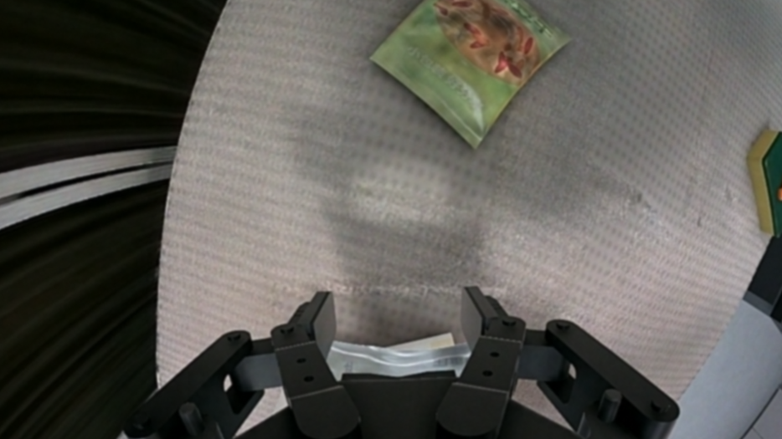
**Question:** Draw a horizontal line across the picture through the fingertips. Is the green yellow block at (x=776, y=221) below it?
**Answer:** no

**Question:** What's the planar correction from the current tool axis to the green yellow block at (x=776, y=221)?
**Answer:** 0.417 m right, then 0.054 m up

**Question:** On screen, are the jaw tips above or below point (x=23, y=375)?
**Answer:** above

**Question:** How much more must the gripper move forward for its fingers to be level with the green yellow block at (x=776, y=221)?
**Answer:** approximately 0.054 m

